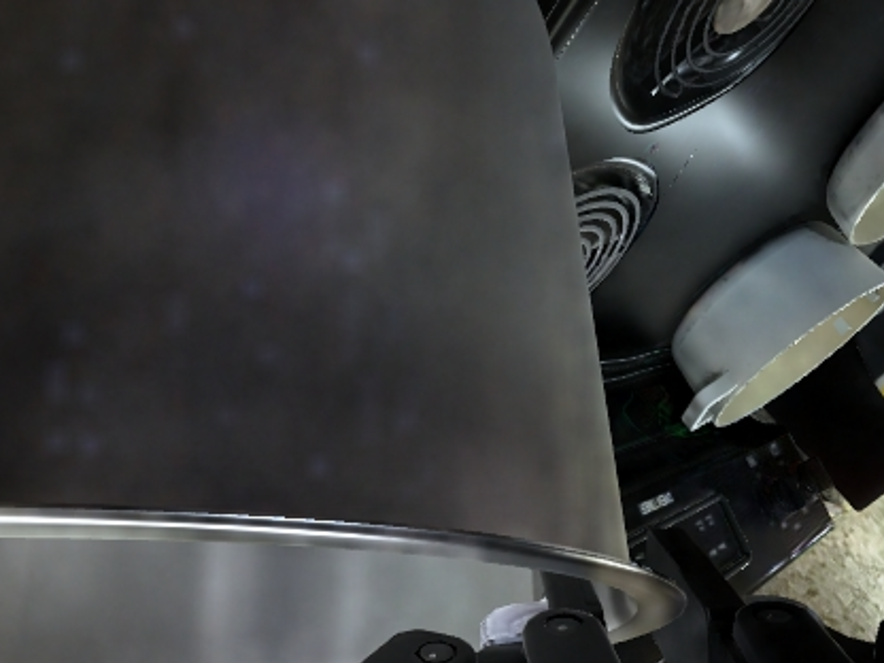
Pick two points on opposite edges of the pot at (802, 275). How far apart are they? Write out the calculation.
Actual span ≈ 22.3 cm
Edge pixels: (689, 384), (858, 248)
Span in the image = sqrt((858 - 689)^2 + (384 - 248)^2) = 217 px
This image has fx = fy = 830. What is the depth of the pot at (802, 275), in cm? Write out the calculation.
Distance = focal length * actual span / span in the image = 830 * 22.3 / 217 = 85.3 cm
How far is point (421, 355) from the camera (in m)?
0.09
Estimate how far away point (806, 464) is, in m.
1.05
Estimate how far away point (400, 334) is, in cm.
8.9
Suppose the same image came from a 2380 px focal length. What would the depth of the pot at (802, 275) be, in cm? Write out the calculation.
Distance = focal length * actual span / span in the image = 2380 * 22.3 / 217 = 244.6 cm
